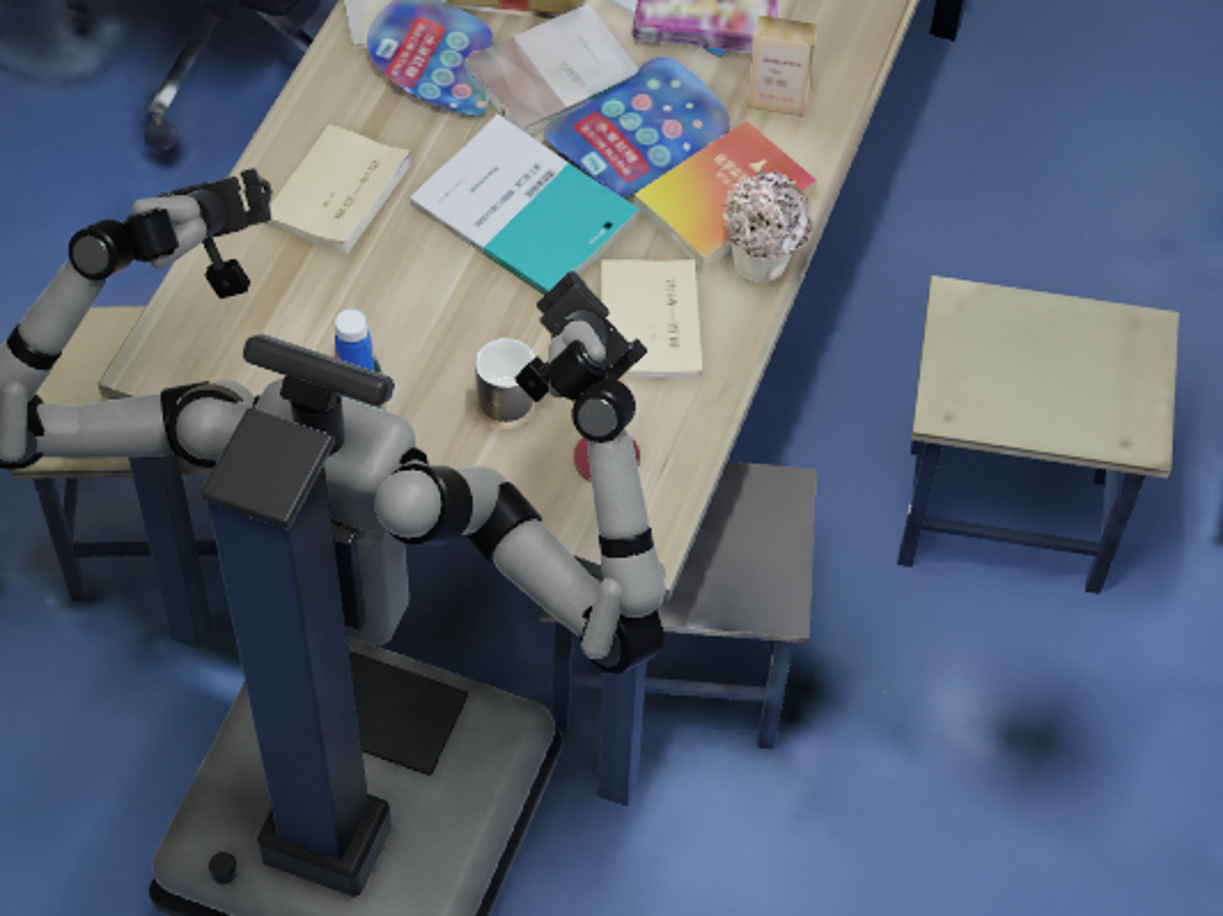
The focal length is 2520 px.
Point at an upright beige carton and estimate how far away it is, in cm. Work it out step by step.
Pixel: (769, 60)
Endpoints: (750, 61), (812, 70)
Apparent size = √((812 - 750)² + (70 - 61)²) = 63 px
Physical size ≈ 9.2 cm
Depth = focal length · physical size / apparent size = 2520 · 9.2 / 63 = 368.0 cm
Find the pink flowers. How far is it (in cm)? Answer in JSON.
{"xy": [781, 212], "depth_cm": 351.0}
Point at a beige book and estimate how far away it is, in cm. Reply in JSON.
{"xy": [315, 200], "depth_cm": 364.9}
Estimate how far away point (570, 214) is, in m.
3.663
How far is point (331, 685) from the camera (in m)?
3.236
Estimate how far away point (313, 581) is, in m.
2.998
